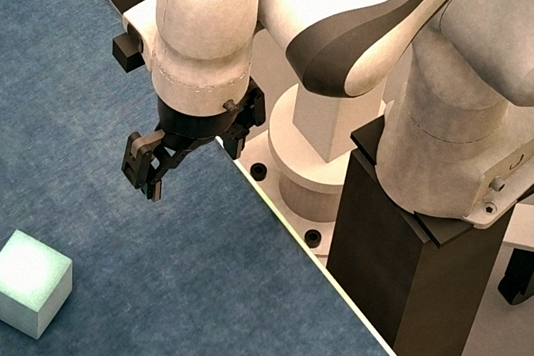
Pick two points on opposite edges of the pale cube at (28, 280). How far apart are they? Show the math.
Real size ≈ 9.7 cm
Endpoints: (4, 321), (49, 246)
Size in pixels = √((49 − 4)² + (321 − 246)²) = 87 px
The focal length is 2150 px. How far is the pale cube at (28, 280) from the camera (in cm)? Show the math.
Depth = focal length × real size ÷ size in pixels = 2150 × 9.7 ÷ 87 = 239.7 cm
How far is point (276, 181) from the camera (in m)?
3.009
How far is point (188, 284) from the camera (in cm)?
234.6
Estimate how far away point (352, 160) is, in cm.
245.6
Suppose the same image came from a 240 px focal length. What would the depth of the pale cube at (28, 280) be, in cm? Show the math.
Depth = focal length × real size ÷ size in pixels = 240 × 9.7 ÷ 87 = 26.8 cm
